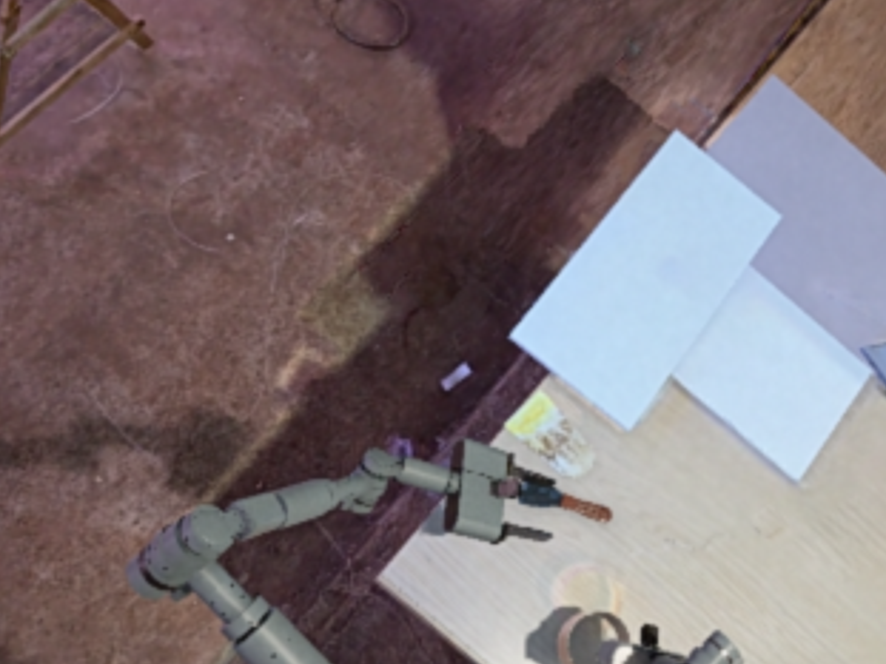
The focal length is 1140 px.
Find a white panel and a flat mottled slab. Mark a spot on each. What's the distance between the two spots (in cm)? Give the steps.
White panel: pixel (784, 377), depth ≈ 229.2 cm
Flat mottled slab: pixel (559, 437), depth ≈ 212.2 cm
Gap across the image ≈ 45.7 cm
Depth gap = 229.2 - 212.2 = 17.0 cm
Distance = √(gap across the image² + depth gap²) = √(45.7² + 17.0²) = 48.8 cm
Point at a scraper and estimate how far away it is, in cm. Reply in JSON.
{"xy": [542, 494], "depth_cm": 207.6}
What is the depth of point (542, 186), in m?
3.459
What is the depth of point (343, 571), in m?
2.858
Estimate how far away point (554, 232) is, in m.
3.426
